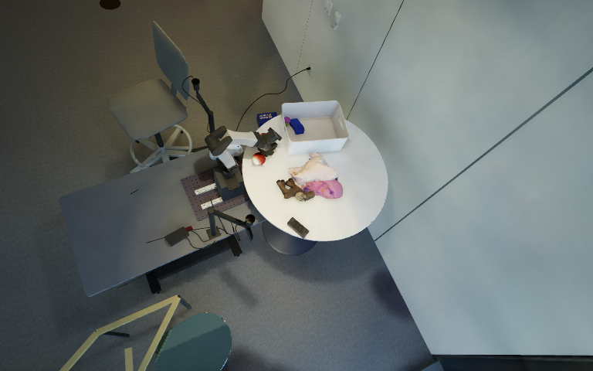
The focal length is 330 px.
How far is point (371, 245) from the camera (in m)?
3.06
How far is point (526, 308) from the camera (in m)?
1.74
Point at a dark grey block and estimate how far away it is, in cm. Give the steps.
Location: (301, 230)
Opposite edges: (289, 220), (306, 234)
Span in the image = sqrt((306 - 289)^2 + (234 - 220)^2) = 22 px
Physical span: about 12.4 cm
Distance from the camera = focal length * physical span / span in the image = 330 * 12.4 / 22 = 186.0 cm
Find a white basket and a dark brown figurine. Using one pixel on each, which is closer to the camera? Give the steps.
White basket: pixel (320, 130), depth: about 217.8 cm
Dark brown figurine: pixel (296, 193), depth: about 186.9 cm
Compare the depths: 186.9 < 217.8
Closer: dark brown figurine
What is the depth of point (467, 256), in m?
2.03
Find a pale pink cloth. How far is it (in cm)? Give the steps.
Location: (320, 171)
Opposite edges: (297, 183), (327, 163)
Span in the image = sqrt((327 - 297)^2 + (183 - 163)^2) = 36 px
Physical span: about 22.4 cm
Distance from the camera = focal length * physical span / span in the image = 330 * 22.4 / 36 = 205.3 cm
